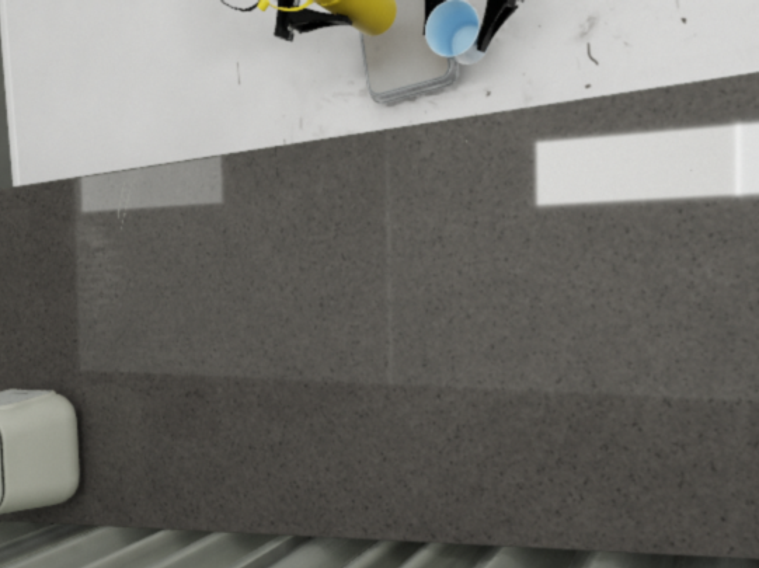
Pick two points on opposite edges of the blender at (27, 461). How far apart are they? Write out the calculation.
True size ≈ 21.5 cm
Endpoints: (12, 390), (38, 507)
Apparent size = √((38 - 12)² + (507 - 390)²) = 120 px
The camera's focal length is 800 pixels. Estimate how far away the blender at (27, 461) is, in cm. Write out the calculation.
Distance = focal length × true size / apparent size = 800 × 21.5 / 120 = 143.3 cm
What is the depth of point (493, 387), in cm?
110.6
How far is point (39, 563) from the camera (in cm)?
126.5
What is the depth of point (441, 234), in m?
1.13
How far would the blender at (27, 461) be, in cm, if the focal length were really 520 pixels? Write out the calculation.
Distance = focal length × true size / apparent size = 520 × 21.5 / 120 = 93.2 cm
